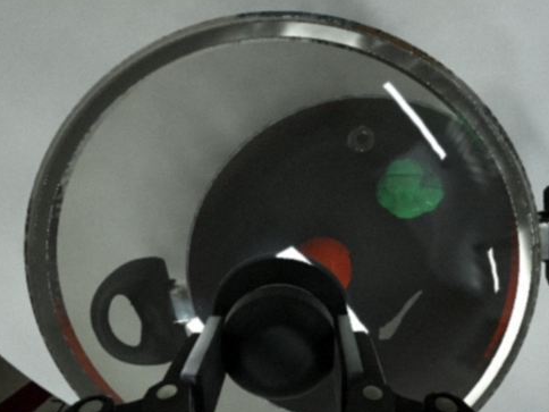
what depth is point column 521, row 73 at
0.314 metres
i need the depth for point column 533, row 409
0.383 metres
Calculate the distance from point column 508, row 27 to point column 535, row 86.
0.058 metres
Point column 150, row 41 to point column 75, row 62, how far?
0.071 metres
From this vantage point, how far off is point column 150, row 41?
0.336 metres
